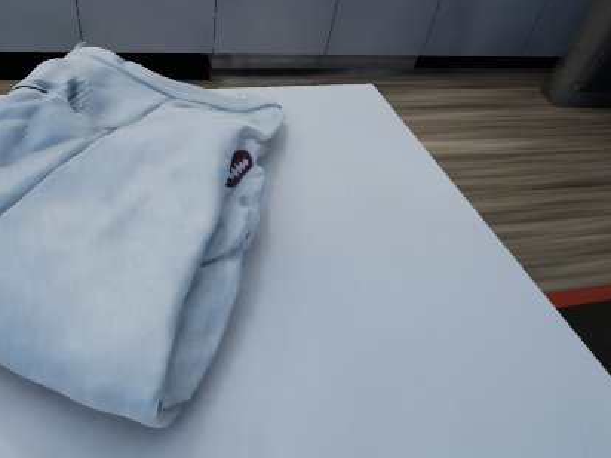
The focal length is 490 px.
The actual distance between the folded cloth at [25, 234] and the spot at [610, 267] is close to 1.660 m.
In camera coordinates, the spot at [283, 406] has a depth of 0.260 m.
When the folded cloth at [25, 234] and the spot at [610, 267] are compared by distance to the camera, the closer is the folded cloth at [25, 234].
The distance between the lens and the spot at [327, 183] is 0.405 m.
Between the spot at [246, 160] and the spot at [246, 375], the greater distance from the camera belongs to the spot at [246, 160].
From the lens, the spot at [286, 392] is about 0.267 m away.
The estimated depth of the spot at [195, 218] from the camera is 0.261 m.
